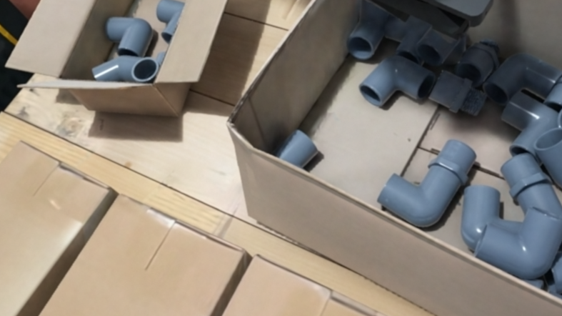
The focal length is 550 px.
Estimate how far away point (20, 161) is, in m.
0.398
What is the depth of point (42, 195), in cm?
37.8
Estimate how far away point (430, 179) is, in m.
0.410
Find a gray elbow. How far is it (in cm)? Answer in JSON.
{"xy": [528, 244], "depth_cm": 35.2}
